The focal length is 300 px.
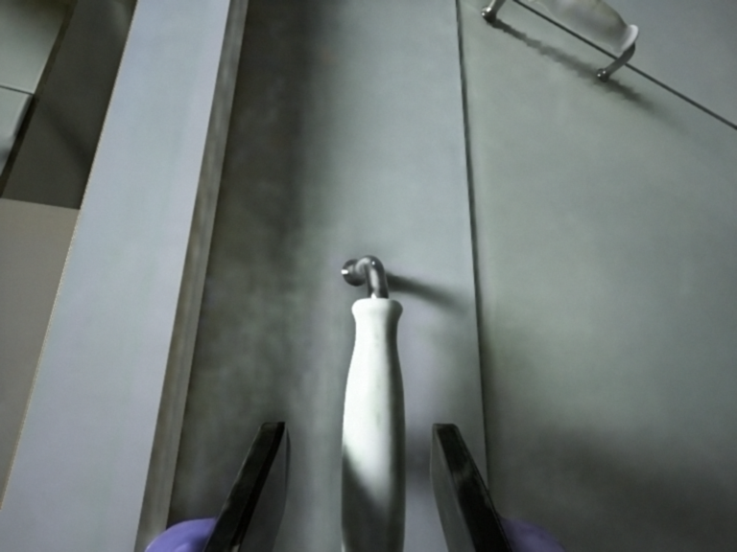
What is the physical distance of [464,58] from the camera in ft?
0.655

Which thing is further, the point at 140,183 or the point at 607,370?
the point at 607,370

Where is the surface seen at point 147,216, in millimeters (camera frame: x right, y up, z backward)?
(-67, 18, -90)

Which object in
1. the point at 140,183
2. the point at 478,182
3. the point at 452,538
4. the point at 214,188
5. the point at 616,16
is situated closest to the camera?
the point at 452,538

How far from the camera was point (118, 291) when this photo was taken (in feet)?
0.274

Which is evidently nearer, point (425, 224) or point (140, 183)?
point (140, 183)

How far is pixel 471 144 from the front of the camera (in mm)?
184

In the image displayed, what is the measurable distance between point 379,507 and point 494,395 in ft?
0.299

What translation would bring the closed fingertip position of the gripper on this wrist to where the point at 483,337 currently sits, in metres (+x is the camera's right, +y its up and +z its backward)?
(0.062, 0.020, -0.062)

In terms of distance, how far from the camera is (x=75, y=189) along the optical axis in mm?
861

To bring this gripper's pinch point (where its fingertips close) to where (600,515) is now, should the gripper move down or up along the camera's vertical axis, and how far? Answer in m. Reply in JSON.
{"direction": "down", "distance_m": 0.076}

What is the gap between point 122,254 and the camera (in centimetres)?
8.6

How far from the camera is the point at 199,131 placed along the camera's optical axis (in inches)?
3.98

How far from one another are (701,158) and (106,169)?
1.593ft

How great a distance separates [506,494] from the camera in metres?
0.141

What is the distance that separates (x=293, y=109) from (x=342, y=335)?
0.107m

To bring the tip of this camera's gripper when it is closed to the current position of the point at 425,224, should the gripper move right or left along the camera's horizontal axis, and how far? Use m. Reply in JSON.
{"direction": "right", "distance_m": 0.032}

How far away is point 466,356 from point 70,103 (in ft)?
3.860

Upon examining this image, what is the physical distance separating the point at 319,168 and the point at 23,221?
22.7cm

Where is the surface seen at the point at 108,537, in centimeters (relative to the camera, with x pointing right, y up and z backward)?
(-6.3, -6.3, -7.2)

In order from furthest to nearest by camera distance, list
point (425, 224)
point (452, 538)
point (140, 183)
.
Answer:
1. point (425, 224)
2. point (140, 183)
3. point (452, 538)

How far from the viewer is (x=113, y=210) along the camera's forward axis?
8.7cm

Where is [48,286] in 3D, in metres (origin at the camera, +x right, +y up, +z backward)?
(-0.218, -0.007, -0.203)

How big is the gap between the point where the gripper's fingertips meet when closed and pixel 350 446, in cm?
0.6

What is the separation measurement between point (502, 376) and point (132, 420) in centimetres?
15.3

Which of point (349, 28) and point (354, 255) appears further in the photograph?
point (349, 28)

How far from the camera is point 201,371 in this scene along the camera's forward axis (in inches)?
4.11
